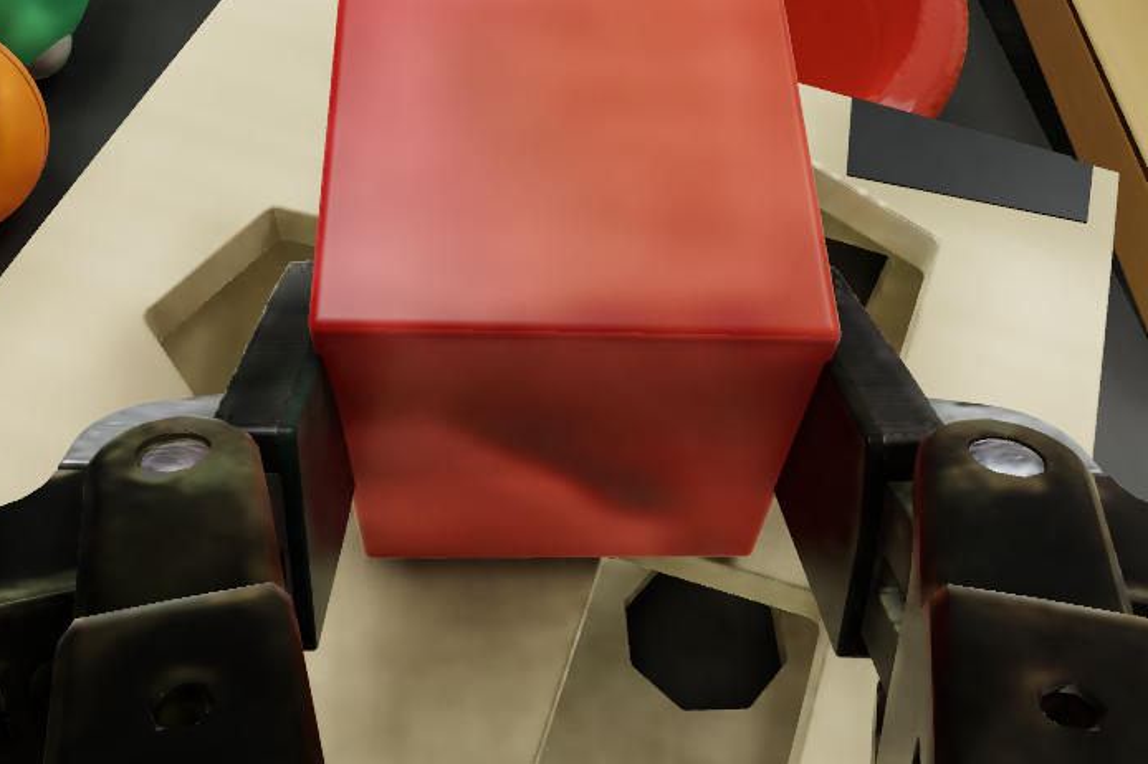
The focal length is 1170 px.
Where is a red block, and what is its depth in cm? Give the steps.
Position in the image: (621, 151)
Edges: (316, 248), (826, 248)
Size in pixels = 826 - 316 = 510 px
True size ≈ 4.5 cm
Distance from the camera = focal length × true size / size in pixels = 1170 × 4.5 / 510 = 10.3 cm
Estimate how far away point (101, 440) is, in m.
0.094
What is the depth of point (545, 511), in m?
0.126
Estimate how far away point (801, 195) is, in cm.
10.6
